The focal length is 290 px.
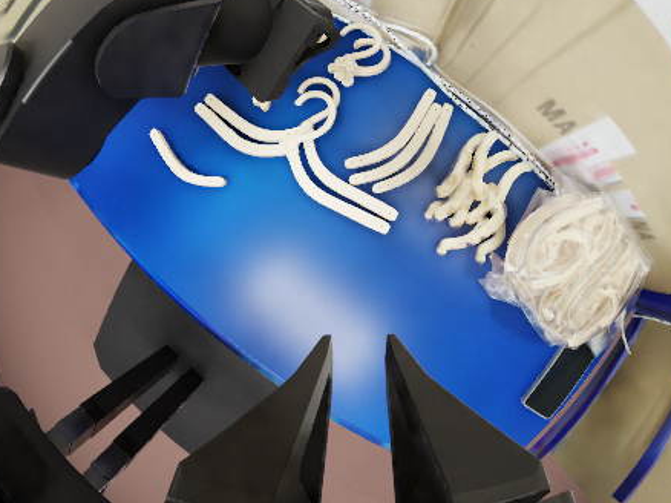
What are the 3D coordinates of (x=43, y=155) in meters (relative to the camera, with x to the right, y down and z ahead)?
(-0.130, -0.041, 0.079)

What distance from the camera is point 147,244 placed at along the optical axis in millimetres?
310

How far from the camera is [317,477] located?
7.4 cm

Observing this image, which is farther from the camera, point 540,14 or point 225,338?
point 225,338

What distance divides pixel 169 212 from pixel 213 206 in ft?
0.201

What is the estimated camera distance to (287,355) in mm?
312

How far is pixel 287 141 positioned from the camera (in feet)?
0.907

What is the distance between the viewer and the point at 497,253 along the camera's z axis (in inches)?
11.37

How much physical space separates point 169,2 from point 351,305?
289mm

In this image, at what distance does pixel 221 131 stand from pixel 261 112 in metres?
0.048

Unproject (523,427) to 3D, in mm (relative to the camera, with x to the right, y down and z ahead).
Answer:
(265, 253, 307)

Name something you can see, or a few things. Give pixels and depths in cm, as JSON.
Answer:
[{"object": "black phone", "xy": [549, 402], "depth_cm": 29.1}, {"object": "off-white curved strip", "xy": [388, 212], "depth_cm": 28.1}, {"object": "beige hanger hook", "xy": [340, 62], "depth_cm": 25.6}]

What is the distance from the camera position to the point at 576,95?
16.1 cm

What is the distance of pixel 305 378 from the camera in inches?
2.90

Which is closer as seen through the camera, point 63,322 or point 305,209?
point 305,209

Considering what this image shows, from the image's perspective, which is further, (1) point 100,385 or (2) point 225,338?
(1) point 100,385

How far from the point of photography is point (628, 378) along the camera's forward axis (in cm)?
28.6

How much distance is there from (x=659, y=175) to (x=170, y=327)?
3.178 ft
